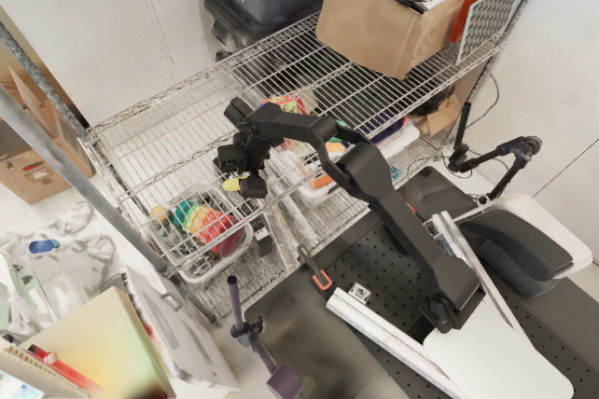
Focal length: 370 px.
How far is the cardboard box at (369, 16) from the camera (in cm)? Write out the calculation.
True size ≈ 42.4 cm
Endpoints: (323, 4), (448, 37)
Size in the image = √((448 - 323)² + (37 - 4)²) = 129 px
Depth = focal length · true size / size in the image = 370 · 42.4 / 129 = 121.6 cm
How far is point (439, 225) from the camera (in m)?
0.810
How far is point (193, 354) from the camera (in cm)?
84.3
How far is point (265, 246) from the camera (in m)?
1.399
